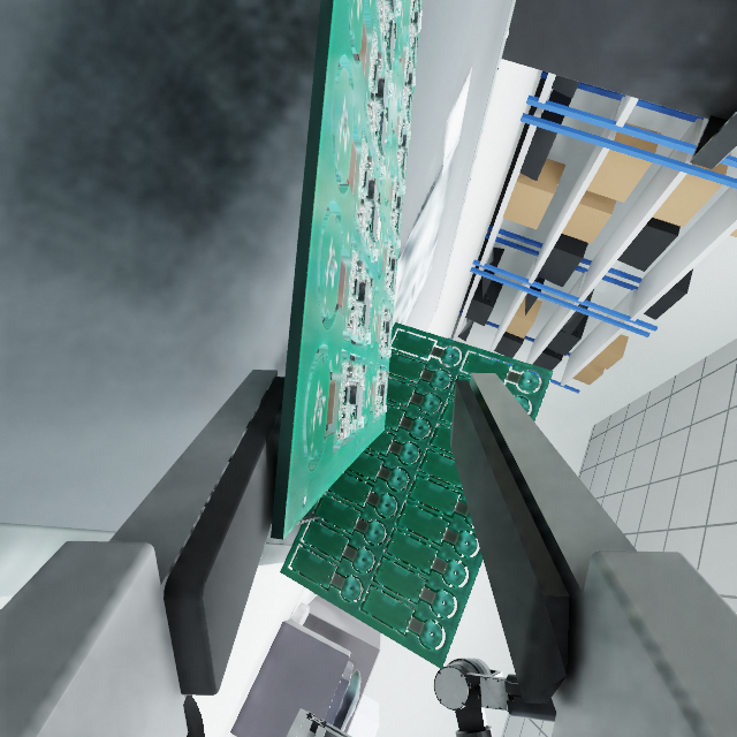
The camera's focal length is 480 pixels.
[INFO] lens-to-point (445, 128) distance: 405 millimetres
[INFO] measured distance point (445, 128) to the green circuit board panel at (357, 211): 364 millimetres
[INFO] distance from point (483, 379) to point (27, 81): 92 millimetres
